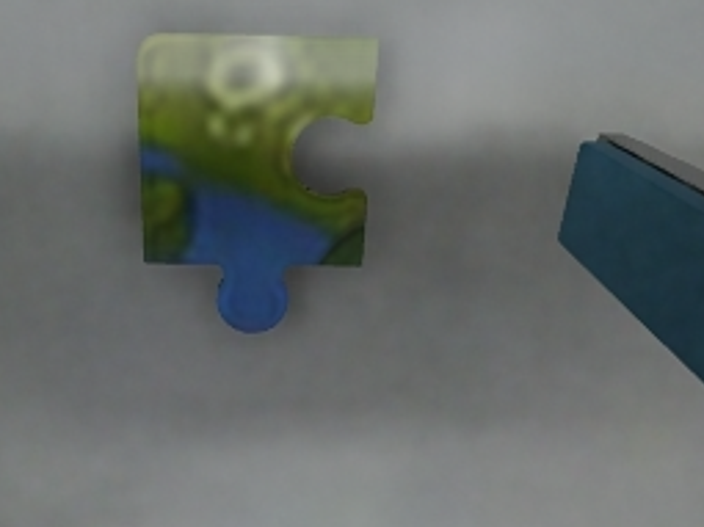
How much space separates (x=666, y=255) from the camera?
74 mm

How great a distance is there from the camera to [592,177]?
8.9 centimetres

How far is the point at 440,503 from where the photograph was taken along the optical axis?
0.144 m

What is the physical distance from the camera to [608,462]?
147 mm

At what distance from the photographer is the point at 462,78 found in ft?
0.373

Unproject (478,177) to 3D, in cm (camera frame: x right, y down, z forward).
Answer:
(2.2, -1.6, 12.0)

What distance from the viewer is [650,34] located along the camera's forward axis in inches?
4.61

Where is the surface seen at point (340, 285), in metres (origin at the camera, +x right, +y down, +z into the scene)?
(-0.004, 0.004, 0.123)

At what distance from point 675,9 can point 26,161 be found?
119 mm

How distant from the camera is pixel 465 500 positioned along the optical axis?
0.144 meters

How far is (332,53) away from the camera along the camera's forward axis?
105 mm

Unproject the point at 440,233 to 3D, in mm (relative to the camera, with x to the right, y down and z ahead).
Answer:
(15, -6, 123)

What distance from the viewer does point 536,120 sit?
0.389ft
